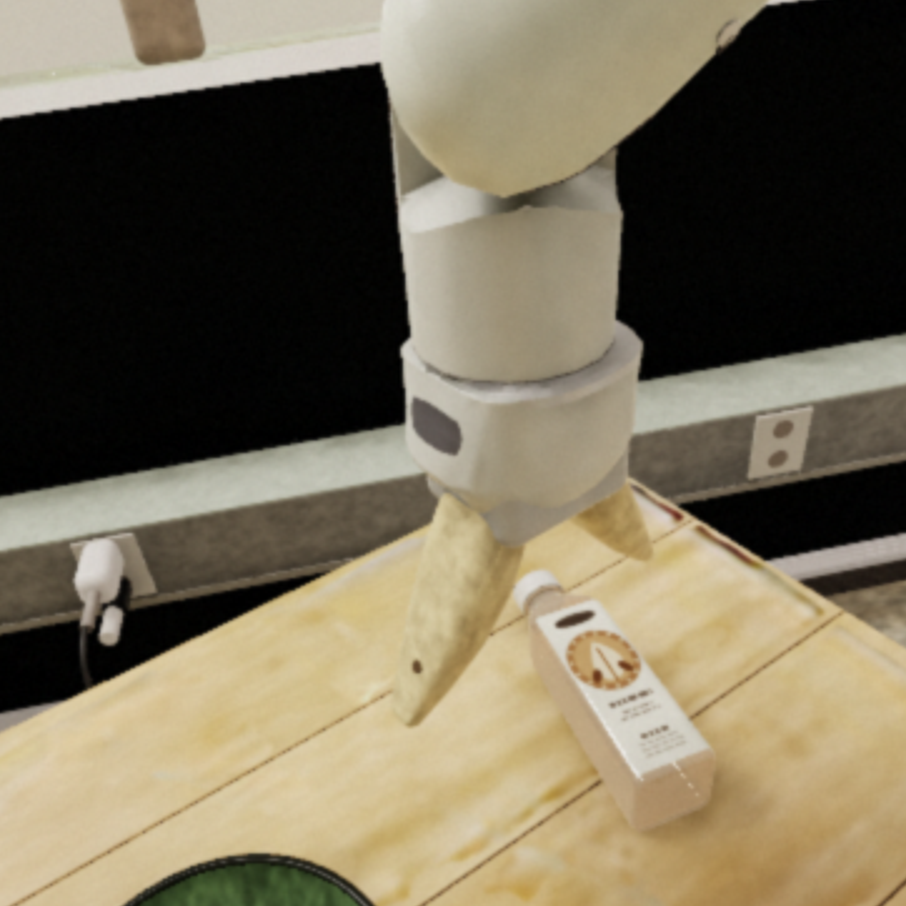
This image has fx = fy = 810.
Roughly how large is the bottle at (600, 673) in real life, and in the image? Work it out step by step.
Real size ≈ 18.7 cm
Endpoints: (547, 585), (686, 813)
Size in the image = √((686 − 547)² + (813 − 585)²) = 267 px
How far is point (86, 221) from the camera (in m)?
0.825
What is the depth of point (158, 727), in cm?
61.5
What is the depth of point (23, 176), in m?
0.793
